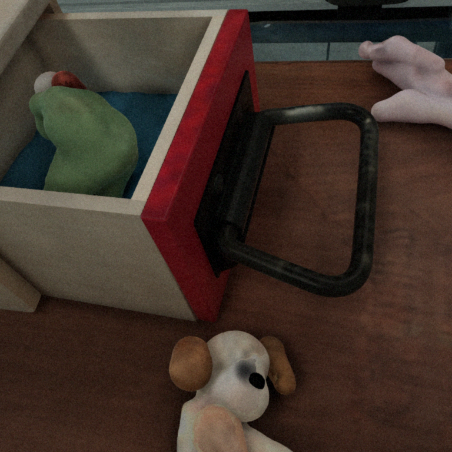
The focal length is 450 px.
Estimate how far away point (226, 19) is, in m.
0.189
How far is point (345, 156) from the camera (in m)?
0.245
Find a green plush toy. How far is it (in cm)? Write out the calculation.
Location: (87, 132)
Opposite edges: (51, 140), (132, 126)
Size in pixels = √((132 − 51)² + (140 − 126)²) = 82 px
Real size ≈ 3.2 cm
Distance from the camera = focal length × real size / size in pixels = 450 × 3.2 / 82 = 17.6 cm
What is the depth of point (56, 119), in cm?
15.9
